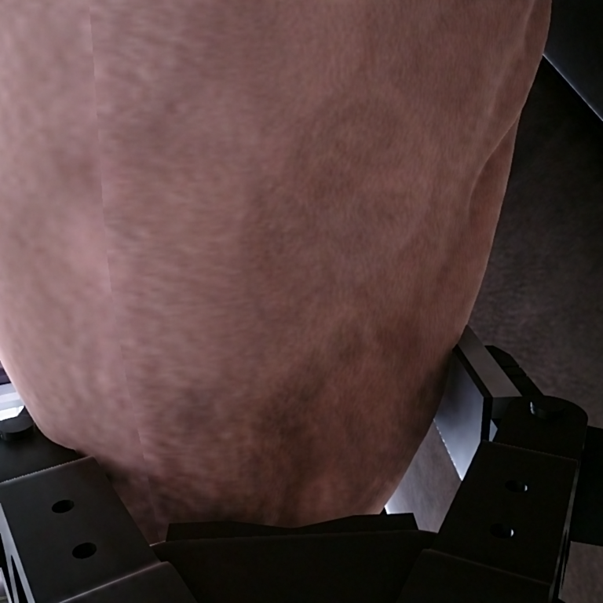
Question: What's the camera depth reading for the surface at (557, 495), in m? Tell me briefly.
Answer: Looks like 0.080 metres.

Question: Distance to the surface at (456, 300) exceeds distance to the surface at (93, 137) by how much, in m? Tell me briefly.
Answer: Approximately 0.042 metres.

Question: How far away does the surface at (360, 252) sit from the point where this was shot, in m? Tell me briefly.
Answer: About 0.111 metres.

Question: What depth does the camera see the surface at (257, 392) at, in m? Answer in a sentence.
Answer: It's roughly 0.100 metres from the lens.

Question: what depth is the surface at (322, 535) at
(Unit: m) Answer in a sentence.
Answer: The depth is 0.083 metres.

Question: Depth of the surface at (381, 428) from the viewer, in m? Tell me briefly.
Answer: 0.118 metres.

